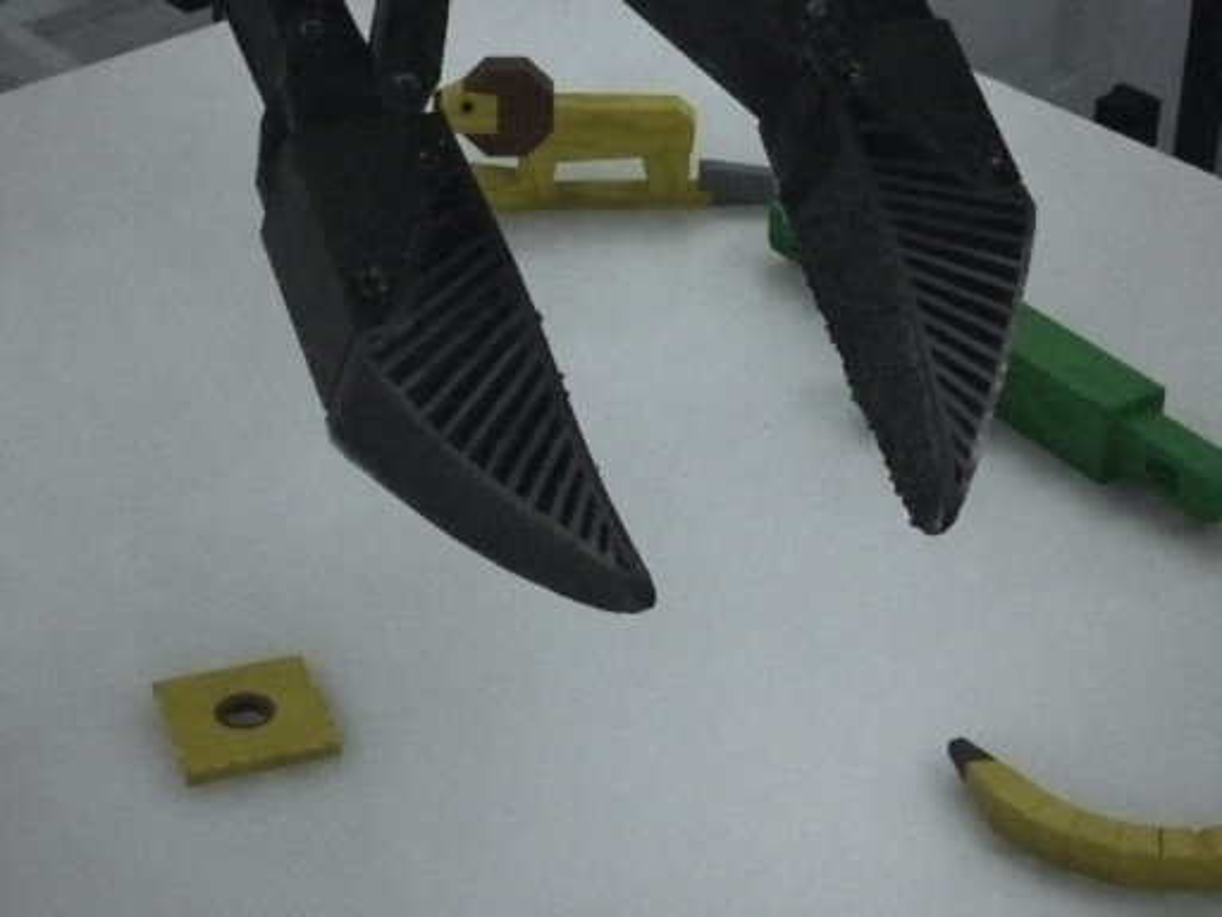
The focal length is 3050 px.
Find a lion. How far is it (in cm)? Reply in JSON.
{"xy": [538, 125], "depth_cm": 70.5}
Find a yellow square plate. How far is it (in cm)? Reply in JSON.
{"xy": [263, 748], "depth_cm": 53.6}
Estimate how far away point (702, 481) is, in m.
0.62
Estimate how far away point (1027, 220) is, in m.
0.46
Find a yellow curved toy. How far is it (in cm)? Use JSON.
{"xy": [991, 779], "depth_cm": 52.3}
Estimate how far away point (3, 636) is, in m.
0.57
